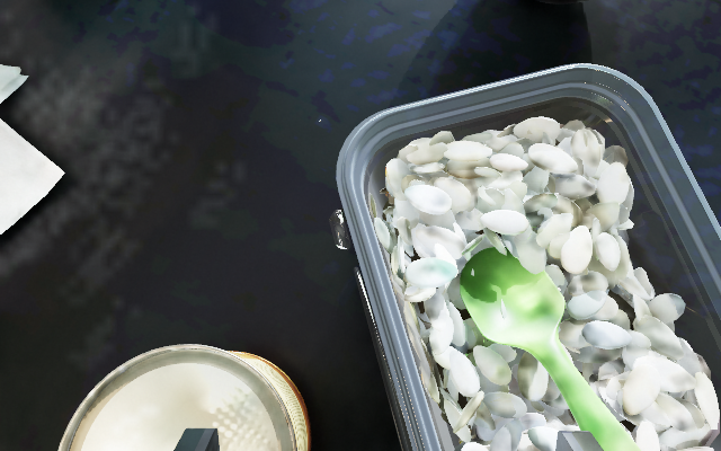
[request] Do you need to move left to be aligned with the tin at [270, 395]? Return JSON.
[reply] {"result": true}
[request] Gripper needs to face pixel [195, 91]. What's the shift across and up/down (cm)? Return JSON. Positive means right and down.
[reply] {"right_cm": -10.5, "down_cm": -9.6}
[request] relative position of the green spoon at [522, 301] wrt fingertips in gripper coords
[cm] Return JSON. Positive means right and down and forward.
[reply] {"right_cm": 6.4, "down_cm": -0.5, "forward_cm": 7.6}
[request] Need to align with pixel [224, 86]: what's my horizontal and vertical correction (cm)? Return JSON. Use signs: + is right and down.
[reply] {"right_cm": -8.8, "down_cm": -10.0}
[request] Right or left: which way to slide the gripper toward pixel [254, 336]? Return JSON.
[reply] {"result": "left"}
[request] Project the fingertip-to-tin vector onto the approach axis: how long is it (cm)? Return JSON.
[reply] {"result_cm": 3.9}
